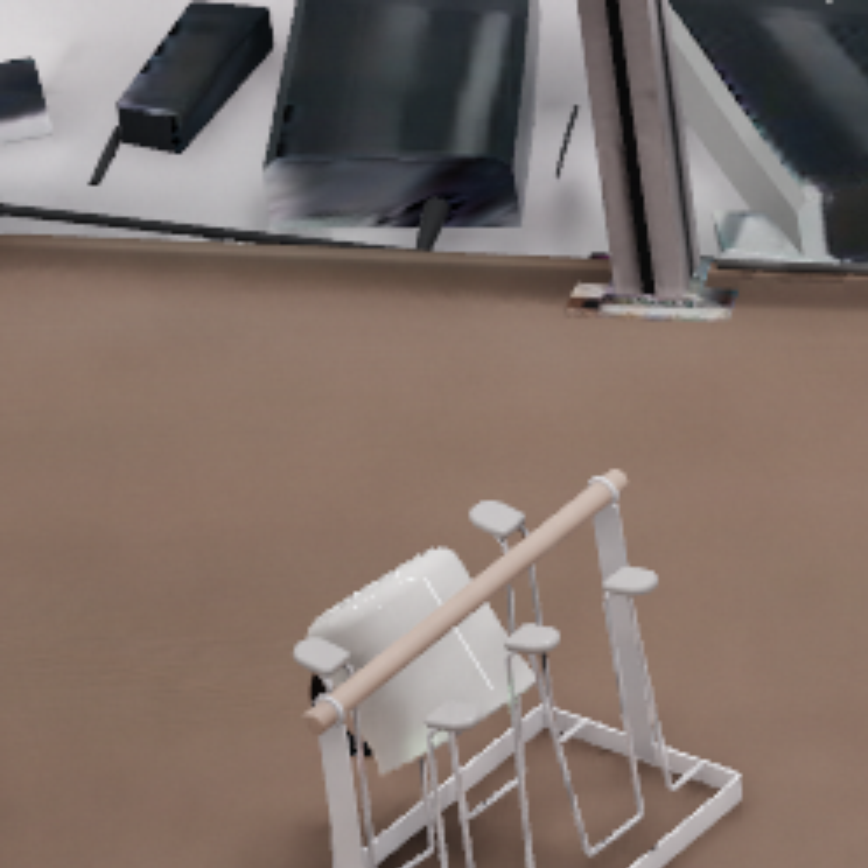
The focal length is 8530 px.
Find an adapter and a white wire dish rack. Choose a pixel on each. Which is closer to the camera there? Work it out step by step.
Adapter: pixel (176, 78), depth: about 492.6 cm
White wire dish rack: pixel (334, 747), depth: about 412.2 cm
Compare the depths: 412.2 < 492.6
Closer: white wire dish rack
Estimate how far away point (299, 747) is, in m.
4.387
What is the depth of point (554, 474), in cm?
458.2
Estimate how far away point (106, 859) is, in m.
4.317
